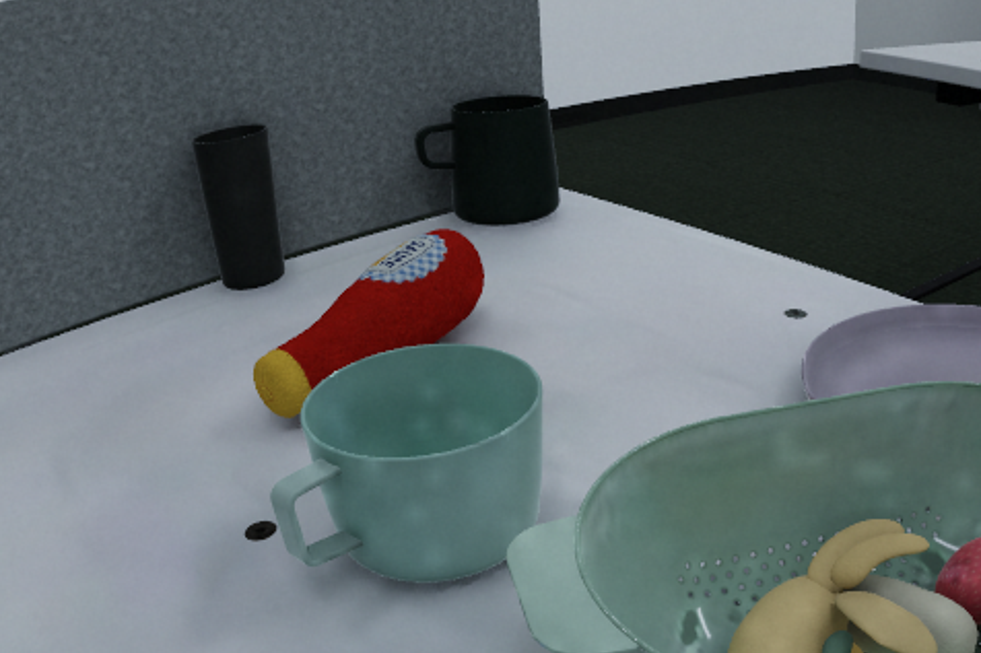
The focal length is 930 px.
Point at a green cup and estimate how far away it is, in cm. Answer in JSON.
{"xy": [423, 478], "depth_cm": 42.1}
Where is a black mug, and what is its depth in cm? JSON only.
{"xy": [487, 151], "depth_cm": 93.3}
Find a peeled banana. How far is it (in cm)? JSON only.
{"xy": [872, 619], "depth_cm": 35.5}
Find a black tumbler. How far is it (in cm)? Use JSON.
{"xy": [258, 254], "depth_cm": 83.7}
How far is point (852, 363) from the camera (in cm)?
65.9
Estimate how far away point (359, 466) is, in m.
0.420
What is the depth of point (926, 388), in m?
0.430
